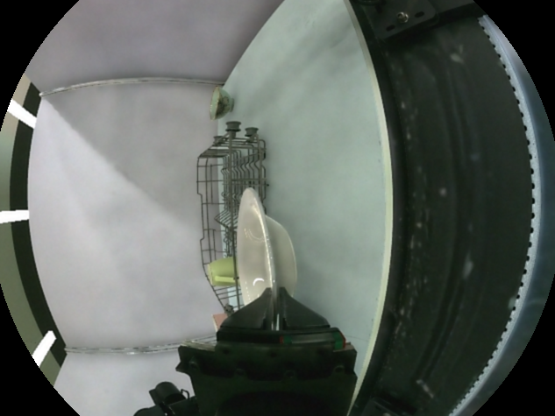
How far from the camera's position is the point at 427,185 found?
0.464 feet

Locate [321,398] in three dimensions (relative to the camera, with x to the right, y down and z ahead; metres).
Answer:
(0.020, 0.085, 0.057)

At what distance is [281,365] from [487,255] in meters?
0.17

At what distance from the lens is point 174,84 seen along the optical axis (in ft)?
2.19

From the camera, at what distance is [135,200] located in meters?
0.62

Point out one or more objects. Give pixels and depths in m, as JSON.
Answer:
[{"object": "grey wire dish rack", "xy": [235, 127], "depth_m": 0.330}, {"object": "green bowl", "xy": [221, 104], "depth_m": 0.530}, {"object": "white round plate", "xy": [269, 250], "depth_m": 0.141}]

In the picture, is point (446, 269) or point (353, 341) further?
point (353, 341)

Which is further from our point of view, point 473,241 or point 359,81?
point 359,81

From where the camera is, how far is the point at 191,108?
0.72 m

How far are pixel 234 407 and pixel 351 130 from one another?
26.2cm

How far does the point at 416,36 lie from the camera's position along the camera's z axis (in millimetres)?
108

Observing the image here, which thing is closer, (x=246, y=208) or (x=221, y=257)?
(x=246, y=208)

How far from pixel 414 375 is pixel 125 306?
941 millimetres

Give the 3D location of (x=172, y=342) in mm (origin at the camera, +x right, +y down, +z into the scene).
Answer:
(-485, 625, 671)

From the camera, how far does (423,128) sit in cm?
13.5

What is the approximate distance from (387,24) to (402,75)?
5.6 centimetres

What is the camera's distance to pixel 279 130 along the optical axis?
13.90 inches

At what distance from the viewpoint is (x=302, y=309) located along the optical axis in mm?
106
